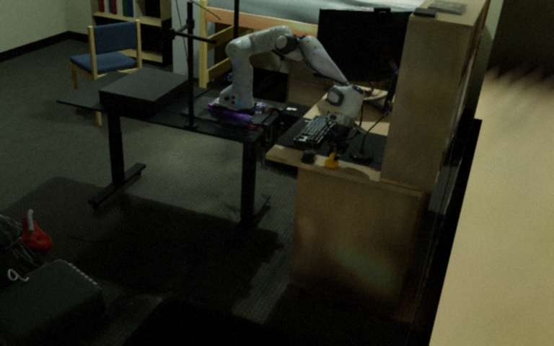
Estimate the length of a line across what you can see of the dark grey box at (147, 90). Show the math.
Real span ≈ 41.0 cm
Opposite edges: (110, 84), (180, 97)
Span in pixels = √((180 - 110)² + (97 - 84)²) = 71 px
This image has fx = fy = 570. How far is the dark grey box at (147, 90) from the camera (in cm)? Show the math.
Depth = focal length · real span / span in pixels = 570 · 41.0 / 71 = 329.2 cm
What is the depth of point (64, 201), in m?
3.731
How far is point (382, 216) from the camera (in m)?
2.746
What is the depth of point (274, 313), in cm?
293.3
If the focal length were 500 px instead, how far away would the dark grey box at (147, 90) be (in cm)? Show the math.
Depth = focal length · real span / span in pixels = 500 · 41.0 / 71 = 288.7 cm
